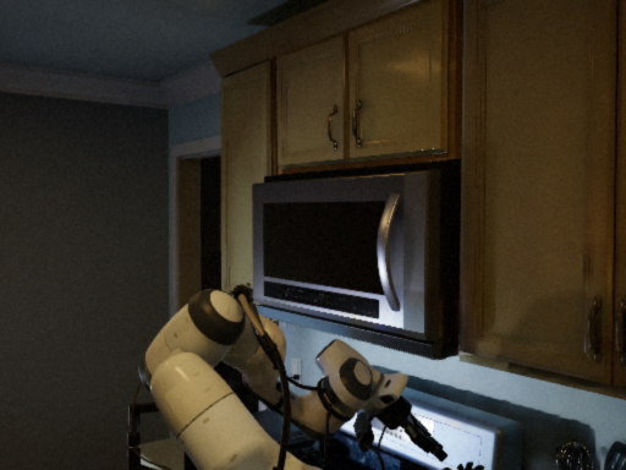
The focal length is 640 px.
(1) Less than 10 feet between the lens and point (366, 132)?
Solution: Yes.
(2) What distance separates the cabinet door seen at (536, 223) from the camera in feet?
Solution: 4.3 feet.
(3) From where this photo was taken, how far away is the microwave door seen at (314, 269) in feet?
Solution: 5.8 feet.
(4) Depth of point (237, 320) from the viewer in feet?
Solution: 3.5 feet.
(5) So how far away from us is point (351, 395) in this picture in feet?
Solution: 4.2 feet.
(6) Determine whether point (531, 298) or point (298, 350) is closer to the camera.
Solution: Point (531, 298).
